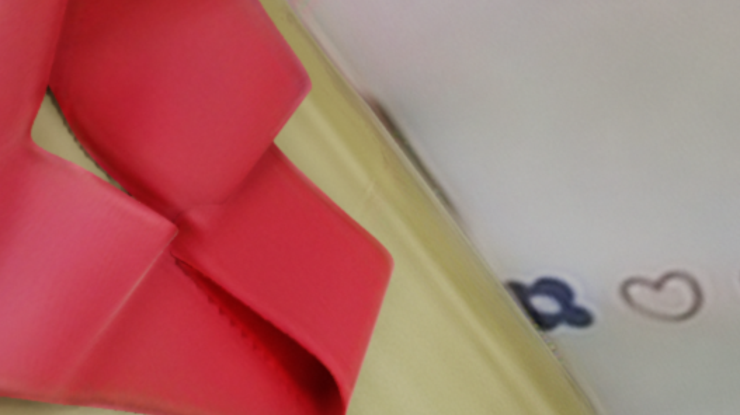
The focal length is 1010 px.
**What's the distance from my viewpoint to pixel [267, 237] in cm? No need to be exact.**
About 27 cm

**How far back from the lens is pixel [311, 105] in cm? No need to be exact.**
About 31 cm

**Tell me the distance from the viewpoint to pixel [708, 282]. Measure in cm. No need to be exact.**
About 34 cm

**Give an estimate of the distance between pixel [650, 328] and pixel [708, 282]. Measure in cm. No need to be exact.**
About 4 cm

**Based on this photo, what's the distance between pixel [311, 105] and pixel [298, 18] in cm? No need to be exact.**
About 3 cm

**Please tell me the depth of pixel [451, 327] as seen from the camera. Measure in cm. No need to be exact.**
About 35 cm

